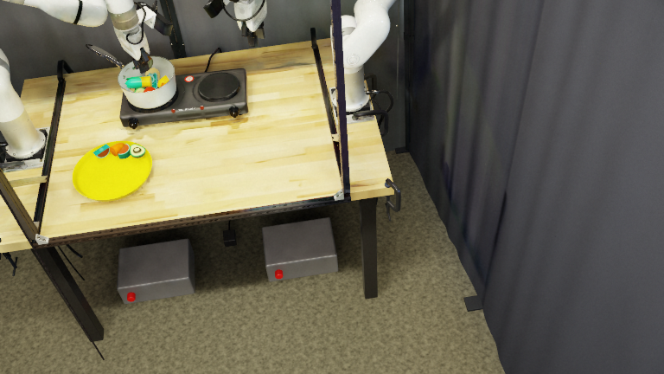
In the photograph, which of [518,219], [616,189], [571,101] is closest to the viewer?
[616,189]

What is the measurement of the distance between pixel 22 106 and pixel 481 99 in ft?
4.685

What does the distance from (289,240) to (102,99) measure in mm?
893

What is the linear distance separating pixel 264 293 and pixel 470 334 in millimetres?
816

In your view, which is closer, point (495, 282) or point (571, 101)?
point (571, 101)

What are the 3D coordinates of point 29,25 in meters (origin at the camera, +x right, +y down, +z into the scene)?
(-1.074, -0.573, 2.510)

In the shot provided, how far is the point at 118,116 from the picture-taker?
2.412 m

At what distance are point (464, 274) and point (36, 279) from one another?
1753mm

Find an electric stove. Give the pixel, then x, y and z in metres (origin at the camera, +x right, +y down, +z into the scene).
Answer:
[211,90], at (-0.402, -0.322, 2.356)

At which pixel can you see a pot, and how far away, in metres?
(157, 97), 2.275 metres

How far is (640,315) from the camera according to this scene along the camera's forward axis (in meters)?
1.423

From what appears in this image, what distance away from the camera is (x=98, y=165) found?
2258 mm

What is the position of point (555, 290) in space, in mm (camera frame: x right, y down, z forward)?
(597, 276, 1887)

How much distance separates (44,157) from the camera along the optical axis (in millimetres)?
2291

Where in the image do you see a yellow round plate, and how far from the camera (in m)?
[134, 171], 2.231 m

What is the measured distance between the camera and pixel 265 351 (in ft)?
8.670

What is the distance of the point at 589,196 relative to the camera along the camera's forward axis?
1581 millimetres

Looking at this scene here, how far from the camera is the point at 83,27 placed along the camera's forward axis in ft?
8.302

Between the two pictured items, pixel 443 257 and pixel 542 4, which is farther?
pixel 443 257

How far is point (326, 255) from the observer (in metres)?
2.769
